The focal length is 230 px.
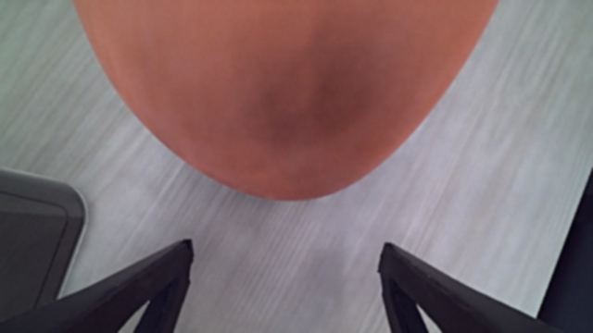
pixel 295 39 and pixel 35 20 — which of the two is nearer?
pixel 295 39

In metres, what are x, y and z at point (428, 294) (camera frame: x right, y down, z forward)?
(0.036, 0.035, 0.061)

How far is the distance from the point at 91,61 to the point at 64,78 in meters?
0.018

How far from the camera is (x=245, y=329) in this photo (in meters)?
0.121

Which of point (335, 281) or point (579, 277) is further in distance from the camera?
point (579, 277)

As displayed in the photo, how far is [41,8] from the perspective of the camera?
14.5 cm

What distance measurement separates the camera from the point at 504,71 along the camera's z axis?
149 mm

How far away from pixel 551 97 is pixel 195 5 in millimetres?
215

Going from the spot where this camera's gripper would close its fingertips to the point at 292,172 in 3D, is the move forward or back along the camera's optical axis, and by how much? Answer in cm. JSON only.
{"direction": "back", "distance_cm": 5.0}

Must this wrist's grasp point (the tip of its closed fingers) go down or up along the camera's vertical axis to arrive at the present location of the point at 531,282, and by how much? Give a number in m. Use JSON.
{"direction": "down", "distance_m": 0.030}

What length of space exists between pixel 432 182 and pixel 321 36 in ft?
0.444

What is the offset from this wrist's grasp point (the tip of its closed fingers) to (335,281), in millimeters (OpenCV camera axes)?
(26, 27, 31)

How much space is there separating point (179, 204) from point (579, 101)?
0.850 ft

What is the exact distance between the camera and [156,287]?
0.069m

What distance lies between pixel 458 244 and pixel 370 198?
0.057 meters

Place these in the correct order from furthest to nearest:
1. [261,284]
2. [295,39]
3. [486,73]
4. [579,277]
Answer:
[579,277], [486,73], [261,284], [295,39]

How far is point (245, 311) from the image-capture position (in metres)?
0.122

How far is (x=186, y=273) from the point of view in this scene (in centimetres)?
8.9

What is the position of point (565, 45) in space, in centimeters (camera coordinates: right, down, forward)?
(18.1, -8.2, 15.3)

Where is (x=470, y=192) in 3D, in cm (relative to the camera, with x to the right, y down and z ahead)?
(10.4, 1.6, 13.6)

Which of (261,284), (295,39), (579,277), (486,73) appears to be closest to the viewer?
(295,39)

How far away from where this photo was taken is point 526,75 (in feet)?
0.488

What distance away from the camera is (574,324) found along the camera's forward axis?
0.883ft

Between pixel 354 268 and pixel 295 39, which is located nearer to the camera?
pixel 295 39

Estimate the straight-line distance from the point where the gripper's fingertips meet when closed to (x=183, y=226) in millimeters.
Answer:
68

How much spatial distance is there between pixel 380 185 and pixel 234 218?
0.087 meters

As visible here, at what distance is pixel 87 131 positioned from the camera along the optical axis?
13.4cm
